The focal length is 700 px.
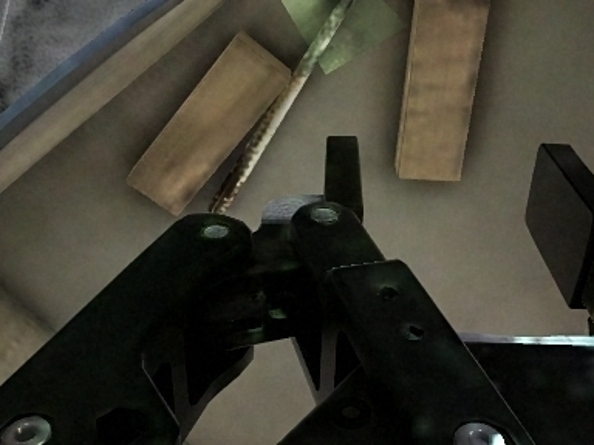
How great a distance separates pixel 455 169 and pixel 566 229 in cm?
14.2

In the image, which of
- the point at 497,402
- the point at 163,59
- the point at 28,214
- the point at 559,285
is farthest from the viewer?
the point at 28,214

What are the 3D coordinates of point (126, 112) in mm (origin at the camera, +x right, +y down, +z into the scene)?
(-69, -45, 289)

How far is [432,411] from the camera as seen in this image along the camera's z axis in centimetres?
7.4

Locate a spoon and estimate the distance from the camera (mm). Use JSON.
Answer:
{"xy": [231, 184], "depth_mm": 298}

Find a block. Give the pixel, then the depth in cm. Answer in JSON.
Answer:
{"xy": [217, 102], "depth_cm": 27.0}

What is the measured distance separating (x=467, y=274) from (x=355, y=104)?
3.85 inches

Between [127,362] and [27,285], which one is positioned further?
[27,285]

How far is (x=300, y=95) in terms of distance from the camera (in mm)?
284

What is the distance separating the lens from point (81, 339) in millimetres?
91

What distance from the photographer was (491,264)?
0.319 metres

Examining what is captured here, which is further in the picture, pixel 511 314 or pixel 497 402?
pixel 511 314

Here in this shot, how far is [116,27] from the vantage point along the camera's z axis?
0.159 m

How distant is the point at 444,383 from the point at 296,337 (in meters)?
0.052

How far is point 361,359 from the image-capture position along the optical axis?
0.088 m

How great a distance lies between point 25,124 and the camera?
188 mm

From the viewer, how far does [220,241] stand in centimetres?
11.3

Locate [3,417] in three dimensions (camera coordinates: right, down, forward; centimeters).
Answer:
(-3.2, 2.2, 7.9)

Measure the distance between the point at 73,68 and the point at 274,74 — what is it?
111mm
